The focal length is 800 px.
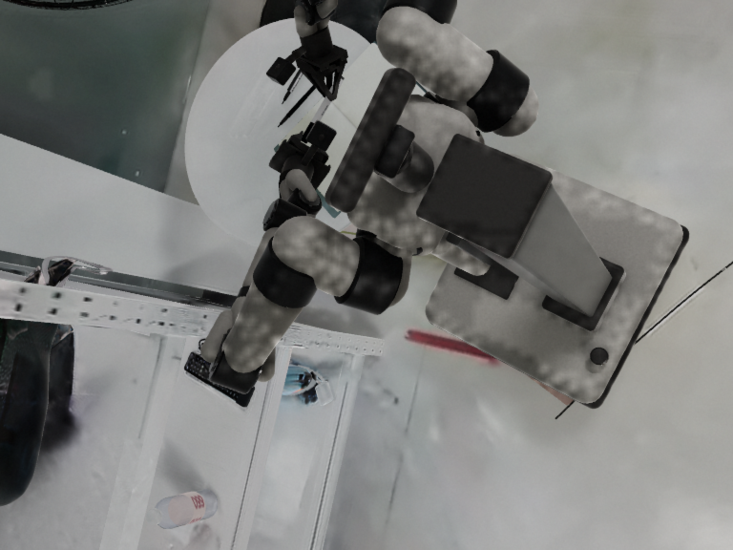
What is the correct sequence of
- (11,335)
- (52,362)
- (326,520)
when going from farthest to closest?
(326,520)
(52,362)
(11,335)

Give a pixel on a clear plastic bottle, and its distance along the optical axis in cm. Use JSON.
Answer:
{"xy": [171, 509], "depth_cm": 154.0}

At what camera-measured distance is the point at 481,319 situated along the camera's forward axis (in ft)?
6.44

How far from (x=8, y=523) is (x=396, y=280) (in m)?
0.84

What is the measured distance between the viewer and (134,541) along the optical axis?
4.331ft

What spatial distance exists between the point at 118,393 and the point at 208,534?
511 mm

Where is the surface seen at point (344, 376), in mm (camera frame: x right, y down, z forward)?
(-58, 265, 2089)

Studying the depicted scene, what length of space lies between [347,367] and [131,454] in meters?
0.86

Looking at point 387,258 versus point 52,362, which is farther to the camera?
point 52,362

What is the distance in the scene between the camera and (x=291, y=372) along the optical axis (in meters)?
2.07

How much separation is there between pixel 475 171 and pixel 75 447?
2.774 feet

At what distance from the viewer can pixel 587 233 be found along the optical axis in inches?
74.68

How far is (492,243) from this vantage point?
3.020 feet

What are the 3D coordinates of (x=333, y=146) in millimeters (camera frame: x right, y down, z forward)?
(-67, -262, 1634)

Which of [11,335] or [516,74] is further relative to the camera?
[11,335]

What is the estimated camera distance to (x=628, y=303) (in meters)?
1.84

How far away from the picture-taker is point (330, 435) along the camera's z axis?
2081mm

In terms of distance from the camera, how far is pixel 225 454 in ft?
5.58
